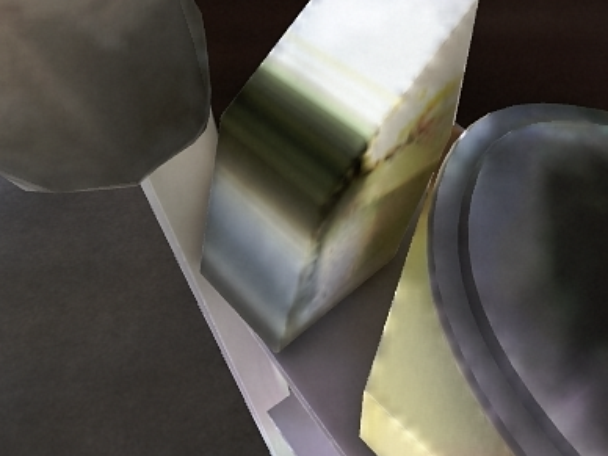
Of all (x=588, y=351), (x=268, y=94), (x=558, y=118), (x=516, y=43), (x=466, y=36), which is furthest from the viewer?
(x=516, y=43)

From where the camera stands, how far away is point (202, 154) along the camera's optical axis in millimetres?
207

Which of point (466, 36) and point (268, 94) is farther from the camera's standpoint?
point (268, 94)

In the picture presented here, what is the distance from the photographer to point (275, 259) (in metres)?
0.197

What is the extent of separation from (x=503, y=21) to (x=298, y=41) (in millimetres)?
267

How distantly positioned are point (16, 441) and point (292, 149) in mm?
813

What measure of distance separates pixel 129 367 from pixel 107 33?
2.760ft

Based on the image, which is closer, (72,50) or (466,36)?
(72,50)

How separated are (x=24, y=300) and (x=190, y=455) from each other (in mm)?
428

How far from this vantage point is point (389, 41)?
6.78 inches

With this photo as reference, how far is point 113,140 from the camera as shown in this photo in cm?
9.5

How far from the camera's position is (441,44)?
0.163 m

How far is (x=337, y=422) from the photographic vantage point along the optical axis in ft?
0.645

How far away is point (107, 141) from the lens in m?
0.094

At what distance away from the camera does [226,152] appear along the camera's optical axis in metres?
0.202

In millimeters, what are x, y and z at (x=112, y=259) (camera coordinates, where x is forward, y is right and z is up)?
(988, -358, -59)

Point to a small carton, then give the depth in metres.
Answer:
(300, 168), 0.175 metres

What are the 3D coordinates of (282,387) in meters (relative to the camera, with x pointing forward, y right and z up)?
(0.409, -0.016, -0.129)
